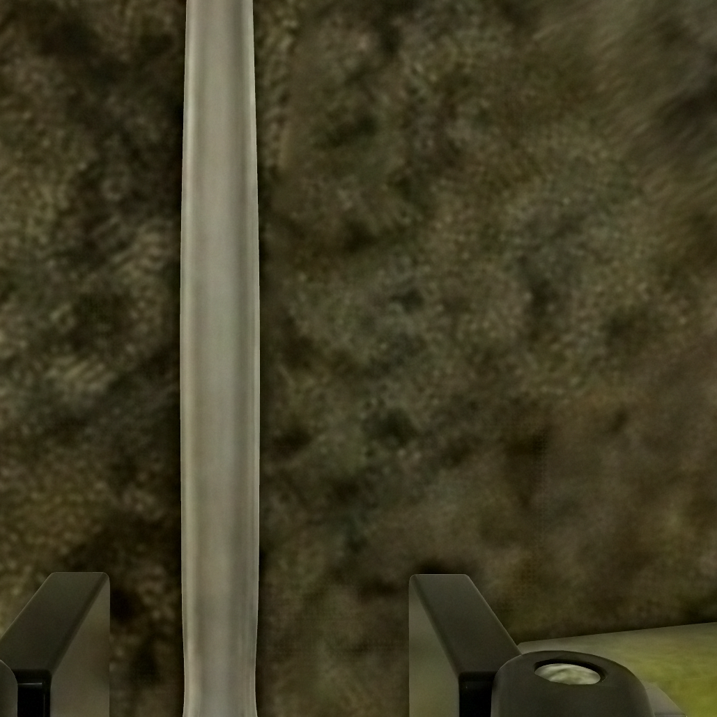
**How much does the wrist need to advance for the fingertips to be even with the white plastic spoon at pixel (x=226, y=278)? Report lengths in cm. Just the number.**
2

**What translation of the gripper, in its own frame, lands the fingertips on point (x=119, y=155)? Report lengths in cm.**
left 2; up 6; forward 2

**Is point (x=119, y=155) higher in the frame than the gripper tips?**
yes

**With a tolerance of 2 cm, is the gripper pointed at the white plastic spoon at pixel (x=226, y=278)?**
no

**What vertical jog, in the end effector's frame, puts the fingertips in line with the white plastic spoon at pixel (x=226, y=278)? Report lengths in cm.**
up 5

